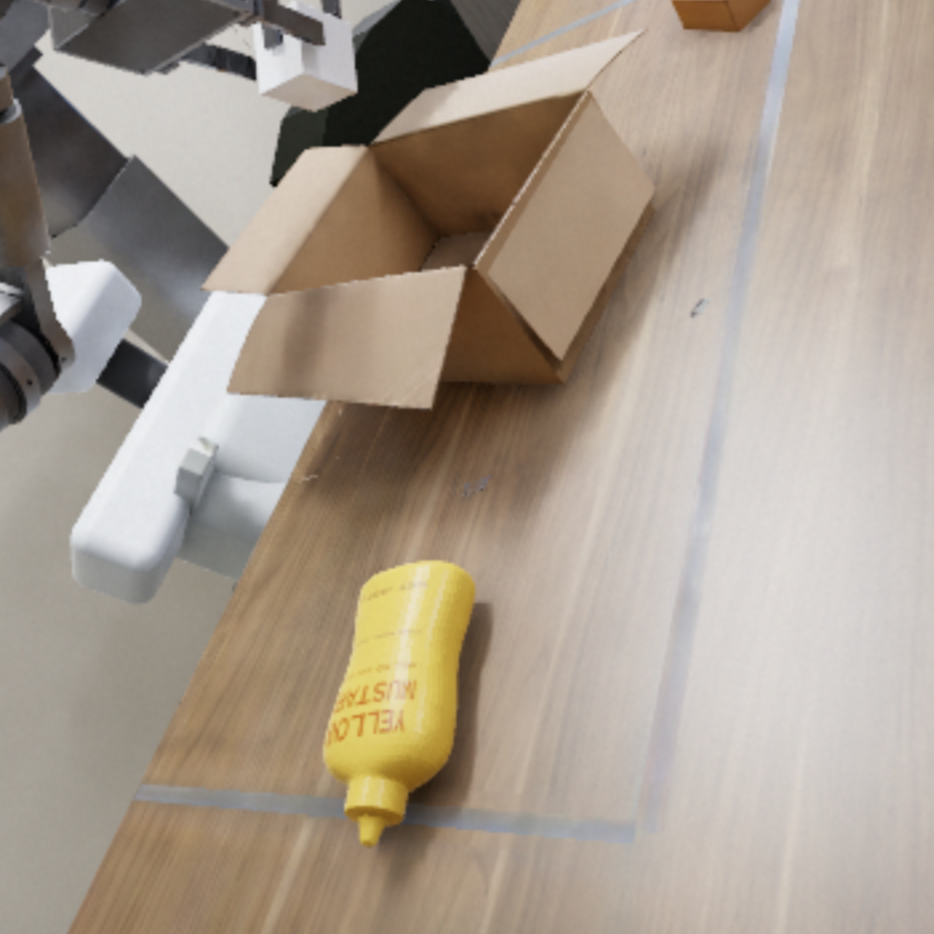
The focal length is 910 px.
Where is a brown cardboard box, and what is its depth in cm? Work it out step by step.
Pixel: (473, 217)
Opposite edges: (259, 294), (653, 193)
Apparent size = sqrt((653 - 259)**2 + (294 - 193)**2) = 407 px
True size ~ 39.4 cm
Distance = focal length * true size / apparent size = 910 * 39.4 / 407 = 88.1 cm
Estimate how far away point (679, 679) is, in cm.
54.1
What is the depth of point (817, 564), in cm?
53.5
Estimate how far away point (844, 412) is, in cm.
59.0
